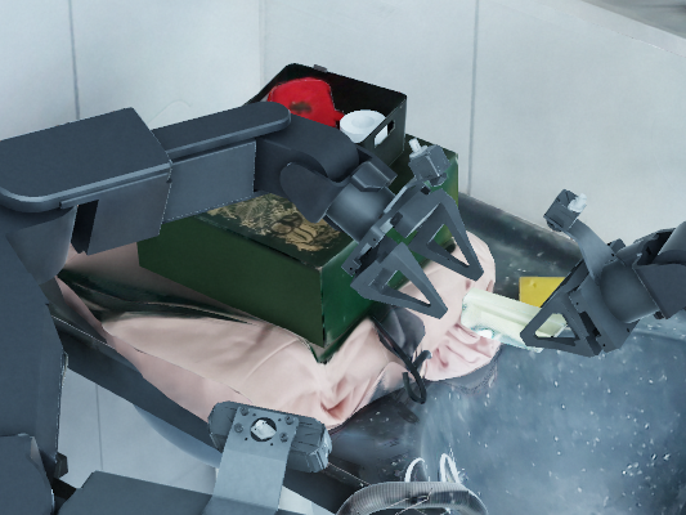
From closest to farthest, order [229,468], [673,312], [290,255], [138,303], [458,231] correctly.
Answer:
1. [229,468]
2. [673,312]
3. [458,231]
4. [290,255]
5. [138,303]

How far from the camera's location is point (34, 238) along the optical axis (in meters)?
2.02

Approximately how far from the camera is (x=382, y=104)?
2444 millimetres

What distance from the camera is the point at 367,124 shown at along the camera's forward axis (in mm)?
2430

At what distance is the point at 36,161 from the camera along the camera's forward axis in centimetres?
202.8

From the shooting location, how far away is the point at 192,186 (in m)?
2.13

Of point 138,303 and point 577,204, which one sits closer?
point 577,204

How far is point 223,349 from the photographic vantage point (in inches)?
94.14

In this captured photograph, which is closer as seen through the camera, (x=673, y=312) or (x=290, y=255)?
(x=673, y=312)

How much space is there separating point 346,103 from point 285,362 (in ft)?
0.98

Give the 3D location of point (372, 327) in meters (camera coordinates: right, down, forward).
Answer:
(0.031, 0.073, 2.423)

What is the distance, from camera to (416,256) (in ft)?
8.08

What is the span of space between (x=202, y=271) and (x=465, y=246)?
0.37m

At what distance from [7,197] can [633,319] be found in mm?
561

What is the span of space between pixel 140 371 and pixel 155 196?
43.7cm

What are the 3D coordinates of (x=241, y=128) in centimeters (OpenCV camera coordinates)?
(-9.4, -12.0, 214.3)

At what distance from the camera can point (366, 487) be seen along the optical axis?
7.461 feet
